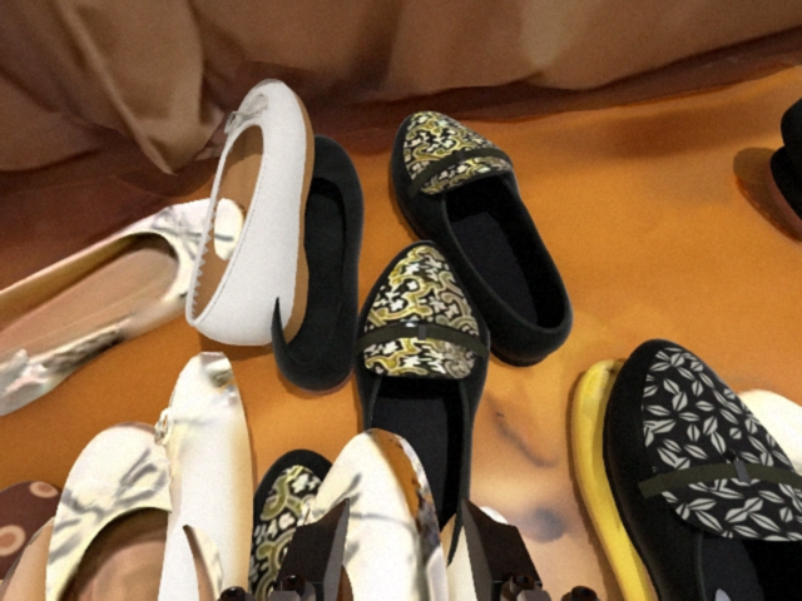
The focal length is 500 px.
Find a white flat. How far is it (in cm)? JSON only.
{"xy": [224, 314], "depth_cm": 29.4}
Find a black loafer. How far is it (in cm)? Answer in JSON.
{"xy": [470, 209], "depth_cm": 39.2}
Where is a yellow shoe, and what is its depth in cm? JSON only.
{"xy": [588, 392], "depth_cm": 31.1}
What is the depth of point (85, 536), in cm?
23.1
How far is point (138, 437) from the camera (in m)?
0.272
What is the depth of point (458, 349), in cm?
29.1
